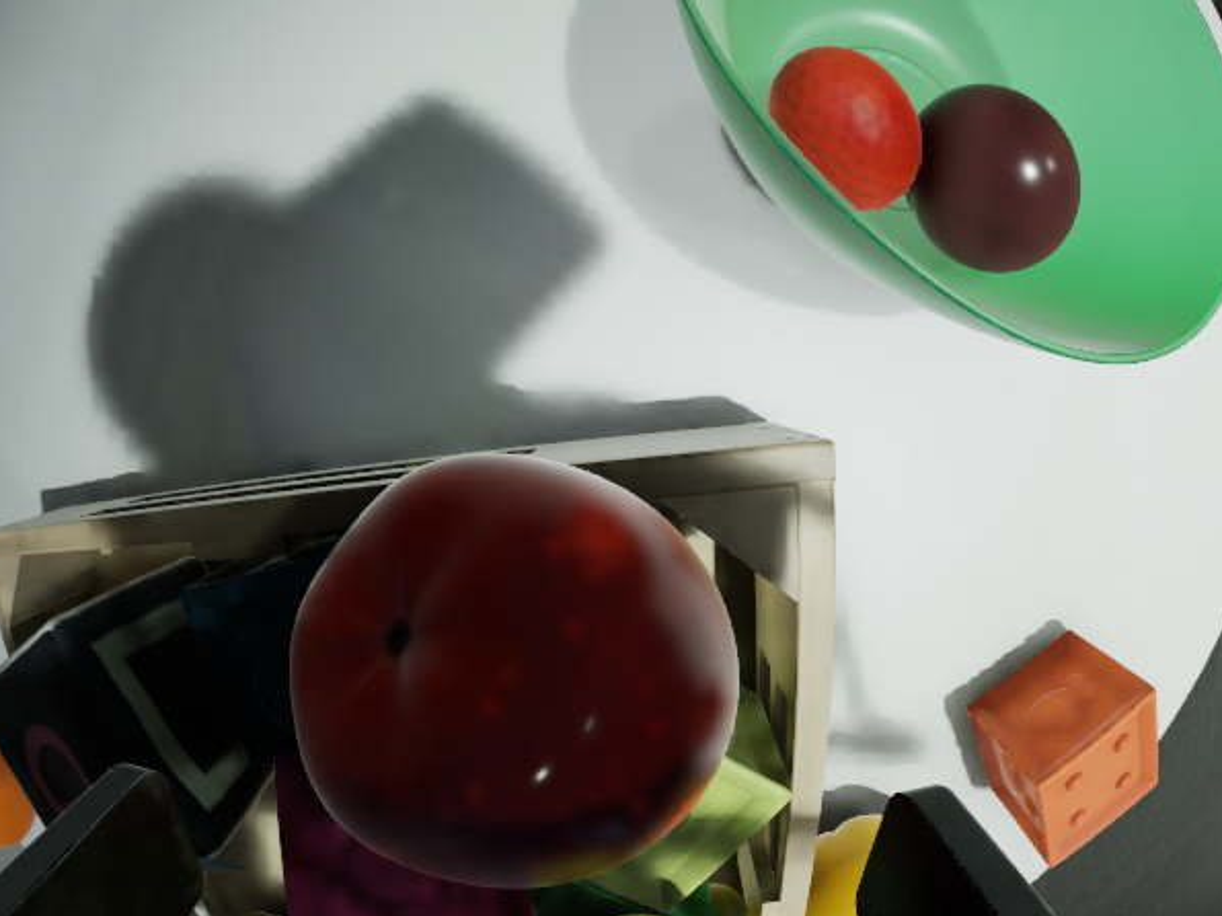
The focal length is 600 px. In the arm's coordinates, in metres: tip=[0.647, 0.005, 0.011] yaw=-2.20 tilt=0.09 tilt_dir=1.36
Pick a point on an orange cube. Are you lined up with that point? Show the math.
Orange cube: at (1062, 711)
Going straight down, the gripper lands at: (570, 614)
Error right in the picture ≈ 0.165 m
Error up in the picture ≈ -0.045 m
Picture right, in the arm's axes = (cos(yaw), sin(yaw)) = (cos(-2.20), sin(-2.20)) = (-0.589, -0.808)
Picture up, in the arm's axes = (-sin(yaw), cos(yaw)) = (0.808, -0.589)
Move = error right × picture right + error up × picture up = 0.165 × (-0.589, -0.808) + (-0.045) × (0.808, -0.589) = (-0.134, -0.107) m
New position = tip + move = (0.647, 0.005) + (-0.134, -0.107) = (0.513, -0.102) m
Distance to move = √((-0.134)² + (-0.107)²) = 0.171 m
Lined up (within 0.02 m)? 0.171 ≥ 0.02, so no
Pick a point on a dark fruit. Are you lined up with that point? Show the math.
Dark fruit: at (997, 192)
Going straight down, the gripper lands at: (570, 614)
Error right in the picture ≈ 0.101 m
Error up in the picture ≈ 0.104 m
Picture right, in the arm's axes = (cos(yaw), sin(yaw)) = (cos(-2.20), sin(-2.20)) = (-0.589, -0.808)
Picture up, in the arm's axes = (-sin(yaw), cos(yaw)) = (0.808, -0.589)
Move = error right × picture right + error up × picture up = 0.101 × (-0.589, -0.808) + 0.104 × (0.808, -0.589) = (0.025, -0.143) m
New position = tip + move = (0.647, 0.005) + (0.025, -0.143) = (0.672, -0.138) m
Distance to move = √(0.025² + (-0.143)²) = 0.145 m
Lined up (within 0.02 m)? 0.145 ≥ 0.02, so no
